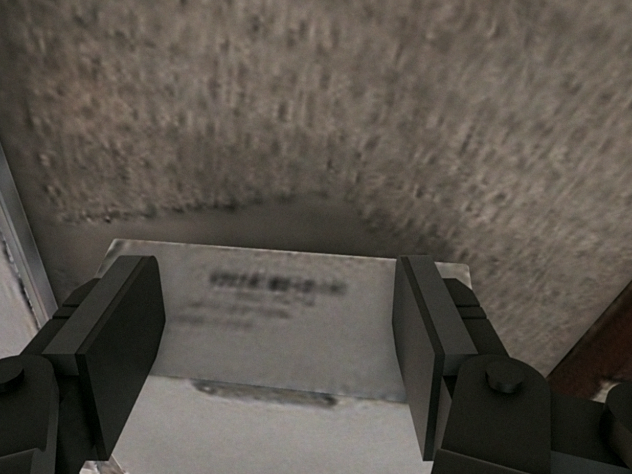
The z-distance from the camera to point (295, 273) is 13.2 cm.
The z-distance from the camera to point (188, 448) is 13.8 cm.
The z-distance from the camera to point (191, 356) is 11.5 cm.
